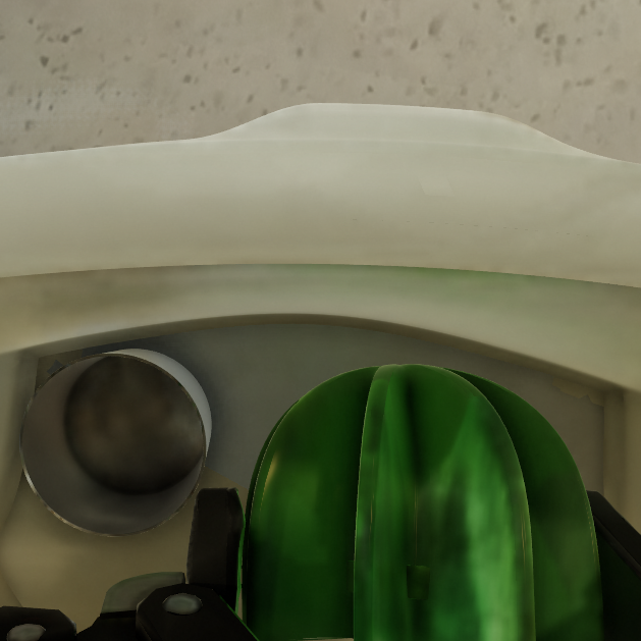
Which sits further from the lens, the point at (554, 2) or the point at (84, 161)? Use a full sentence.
Between the point at (84, 161) and the point at (554, 2), the greater distance from the camera belongs to the point at (554, 2).

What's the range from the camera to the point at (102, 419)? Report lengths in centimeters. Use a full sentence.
The z-distance from the camera to the point at (102, 419) is 27.3 cm.

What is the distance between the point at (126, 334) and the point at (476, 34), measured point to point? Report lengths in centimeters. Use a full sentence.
A string stretched from the point at (126, 334) to the point at (476, 34) would measure 14.2 cm.

